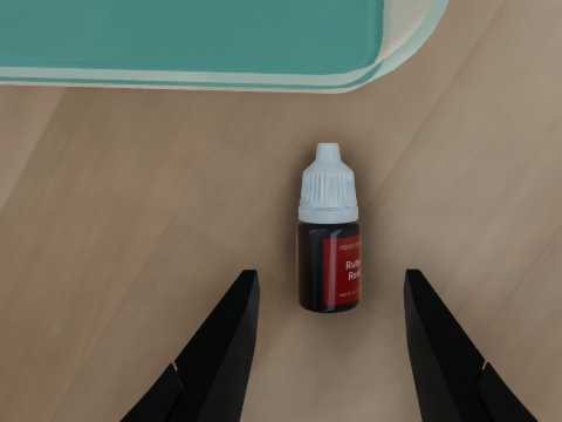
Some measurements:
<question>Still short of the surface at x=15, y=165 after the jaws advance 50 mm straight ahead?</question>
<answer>No.</answer>
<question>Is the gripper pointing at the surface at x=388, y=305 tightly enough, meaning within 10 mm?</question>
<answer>No.</answer>
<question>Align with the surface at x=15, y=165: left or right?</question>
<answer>Left.</answer>
